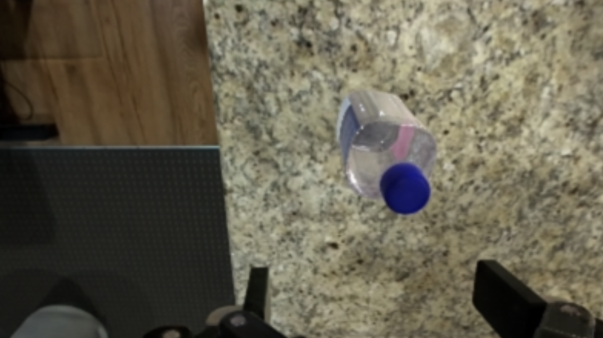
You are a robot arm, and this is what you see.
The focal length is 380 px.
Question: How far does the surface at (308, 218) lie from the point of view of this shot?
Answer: 46 cm

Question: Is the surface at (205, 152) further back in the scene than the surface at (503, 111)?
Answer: yes

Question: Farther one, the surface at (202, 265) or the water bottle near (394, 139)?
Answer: the surface at (202, 265)

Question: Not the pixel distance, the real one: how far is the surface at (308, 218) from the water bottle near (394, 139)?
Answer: 21 cm

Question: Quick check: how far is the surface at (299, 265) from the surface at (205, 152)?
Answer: 93 cm

